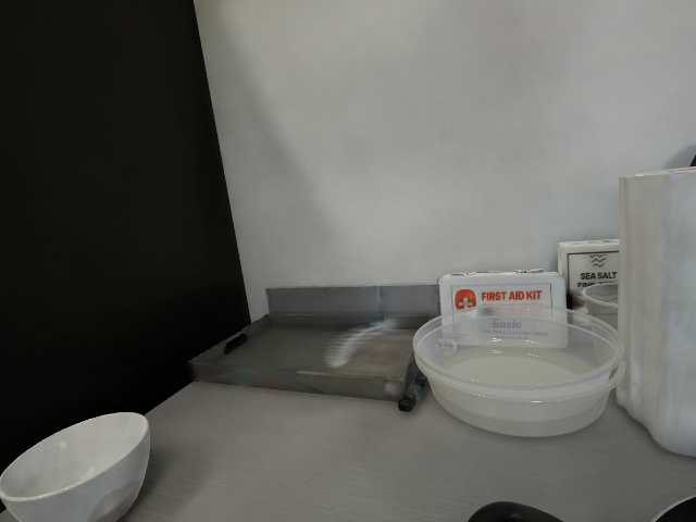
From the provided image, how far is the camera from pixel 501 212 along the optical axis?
0.687 metres

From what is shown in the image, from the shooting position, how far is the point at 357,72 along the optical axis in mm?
728

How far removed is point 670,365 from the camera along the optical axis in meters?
0.365

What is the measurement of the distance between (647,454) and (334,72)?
2.503ft

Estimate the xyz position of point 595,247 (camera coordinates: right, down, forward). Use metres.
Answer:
(0.388, -0.021, 0.580)

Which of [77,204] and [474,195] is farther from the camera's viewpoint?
[474,195]

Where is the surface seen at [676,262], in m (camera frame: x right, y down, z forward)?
(0.308, 0.002, 0.346)

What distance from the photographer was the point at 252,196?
2.888 ft

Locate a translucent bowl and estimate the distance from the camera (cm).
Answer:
(531,360), 55.2 cm

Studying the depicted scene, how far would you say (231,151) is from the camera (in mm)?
876

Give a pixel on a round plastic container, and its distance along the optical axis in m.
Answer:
(468, 400), 0.437 m

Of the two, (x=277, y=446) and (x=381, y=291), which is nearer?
(x=277, y=446)

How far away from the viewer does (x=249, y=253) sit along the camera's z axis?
920 millimetres

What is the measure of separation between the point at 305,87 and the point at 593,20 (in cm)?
51.3

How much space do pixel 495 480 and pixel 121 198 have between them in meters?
0.694

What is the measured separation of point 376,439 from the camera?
45.7 centimetres

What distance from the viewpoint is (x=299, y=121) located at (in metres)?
0.795

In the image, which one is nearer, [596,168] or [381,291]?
[596,168]

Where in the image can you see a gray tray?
(342, 360)

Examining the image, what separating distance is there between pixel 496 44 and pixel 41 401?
90.0cm
